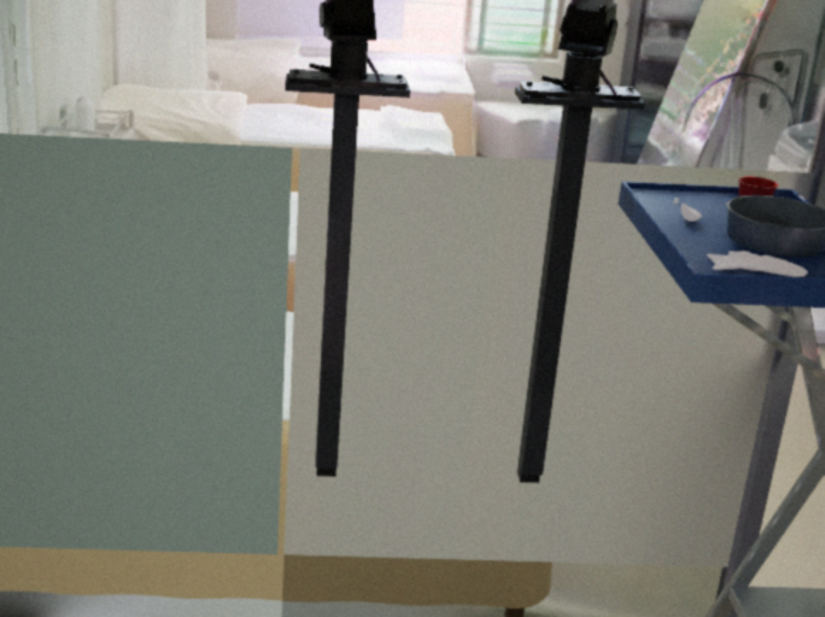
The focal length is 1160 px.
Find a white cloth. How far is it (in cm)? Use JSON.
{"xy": [776, 264], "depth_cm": 185.3}
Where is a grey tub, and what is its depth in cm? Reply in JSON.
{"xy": [753, 229], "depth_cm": 192.4}
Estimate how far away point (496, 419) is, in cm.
270.5
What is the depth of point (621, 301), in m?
2.600
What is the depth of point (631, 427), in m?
2.728
